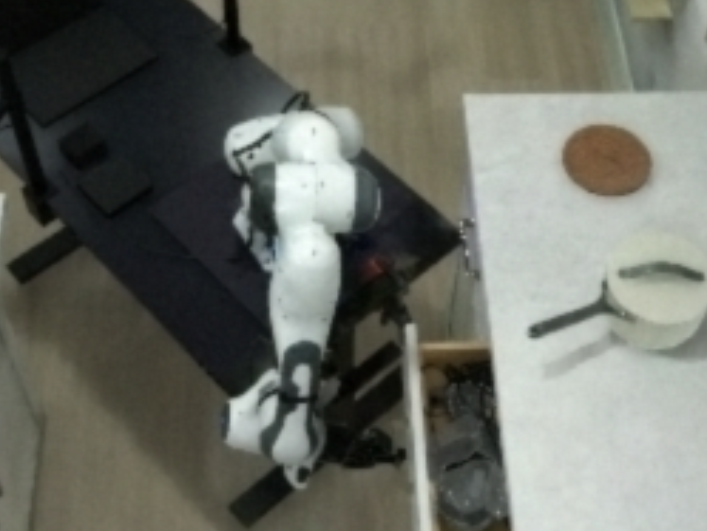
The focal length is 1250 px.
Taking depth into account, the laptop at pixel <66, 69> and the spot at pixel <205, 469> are 1.05 m apart.
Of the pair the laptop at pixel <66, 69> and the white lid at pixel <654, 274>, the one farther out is the laptop.
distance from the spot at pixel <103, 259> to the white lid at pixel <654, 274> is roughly 1.12 m
